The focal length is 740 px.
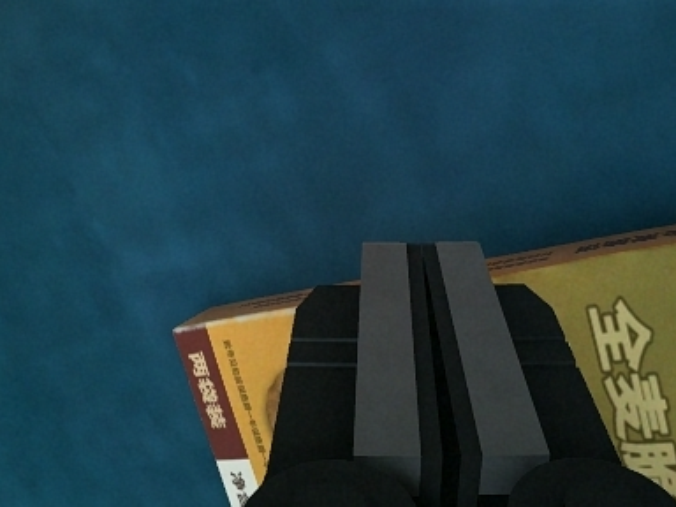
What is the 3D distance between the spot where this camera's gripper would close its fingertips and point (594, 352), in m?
0.096

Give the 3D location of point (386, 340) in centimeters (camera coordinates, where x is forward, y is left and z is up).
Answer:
(6.7, -0.4, -0.8)

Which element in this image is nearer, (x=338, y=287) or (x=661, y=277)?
(x=338, y=287)

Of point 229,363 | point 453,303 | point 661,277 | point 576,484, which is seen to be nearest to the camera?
point 576,484

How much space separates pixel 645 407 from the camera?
0.165 m

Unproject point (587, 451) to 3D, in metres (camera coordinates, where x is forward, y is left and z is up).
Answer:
(0.060, -0.020, -0.016)

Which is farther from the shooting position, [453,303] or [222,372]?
[222,372]

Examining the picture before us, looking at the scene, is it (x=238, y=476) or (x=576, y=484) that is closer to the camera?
(x=576, y=484)

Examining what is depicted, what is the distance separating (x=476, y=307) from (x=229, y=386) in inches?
6.17

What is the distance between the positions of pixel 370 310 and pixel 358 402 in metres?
0.014

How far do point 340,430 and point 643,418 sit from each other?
0.127 meters

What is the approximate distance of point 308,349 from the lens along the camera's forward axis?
73mm

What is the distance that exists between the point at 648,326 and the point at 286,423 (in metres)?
0.121

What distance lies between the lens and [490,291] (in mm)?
74

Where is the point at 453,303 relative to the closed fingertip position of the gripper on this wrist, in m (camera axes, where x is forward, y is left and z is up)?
(-0.013, -0.002, 0.005)

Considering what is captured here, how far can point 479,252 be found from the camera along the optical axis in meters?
0.082

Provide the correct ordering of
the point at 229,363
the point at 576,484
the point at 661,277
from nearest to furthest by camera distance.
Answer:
1. the point at 576,484
2. the point at 661,277
3. the point at 229,363

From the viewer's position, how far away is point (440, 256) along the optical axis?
0.081m

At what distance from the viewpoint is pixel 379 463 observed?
0.180 ft

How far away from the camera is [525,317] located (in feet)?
0.253

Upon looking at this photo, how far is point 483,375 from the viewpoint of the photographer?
0.063 metres

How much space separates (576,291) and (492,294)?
9.9cm

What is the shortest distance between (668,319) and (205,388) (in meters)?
0.131

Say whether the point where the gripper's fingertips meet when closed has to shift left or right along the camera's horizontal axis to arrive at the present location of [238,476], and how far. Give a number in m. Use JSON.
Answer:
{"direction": "left", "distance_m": 0.040}

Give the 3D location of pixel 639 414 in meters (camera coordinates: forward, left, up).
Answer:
(0.166, -0.069, -0.037)

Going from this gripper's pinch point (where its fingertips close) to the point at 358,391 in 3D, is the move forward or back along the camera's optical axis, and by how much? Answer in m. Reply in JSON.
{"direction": "back", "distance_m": 0.025}

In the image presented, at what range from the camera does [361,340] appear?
67 mm
